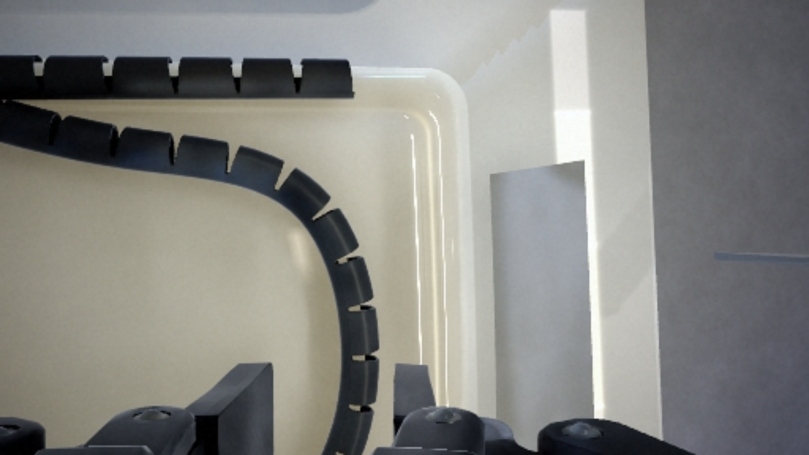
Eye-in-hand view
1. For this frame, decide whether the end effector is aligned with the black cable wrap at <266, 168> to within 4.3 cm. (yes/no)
no
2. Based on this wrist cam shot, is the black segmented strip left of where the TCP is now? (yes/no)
yes
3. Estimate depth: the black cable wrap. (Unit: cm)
16.0 cm
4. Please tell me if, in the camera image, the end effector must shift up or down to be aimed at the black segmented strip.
up
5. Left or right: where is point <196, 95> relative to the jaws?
left
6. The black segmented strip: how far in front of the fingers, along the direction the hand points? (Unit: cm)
2.6 cm
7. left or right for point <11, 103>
left
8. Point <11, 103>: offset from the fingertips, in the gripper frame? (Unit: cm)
left 7.9 cm, then up 6.9 cm, then forward 1.7 cm
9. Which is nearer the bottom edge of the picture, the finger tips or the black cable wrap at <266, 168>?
the finger tips
